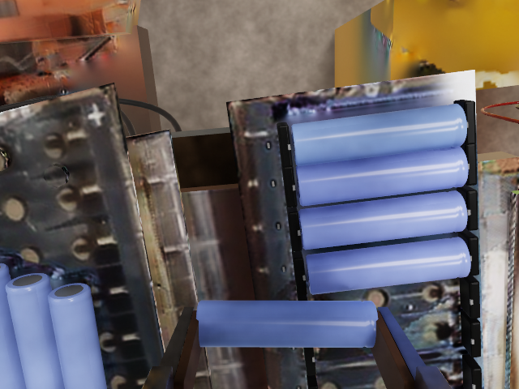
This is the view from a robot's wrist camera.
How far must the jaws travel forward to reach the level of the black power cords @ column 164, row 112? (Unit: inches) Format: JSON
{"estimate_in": 12.5}
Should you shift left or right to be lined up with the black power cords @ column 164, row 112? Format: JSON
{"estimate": "left"}
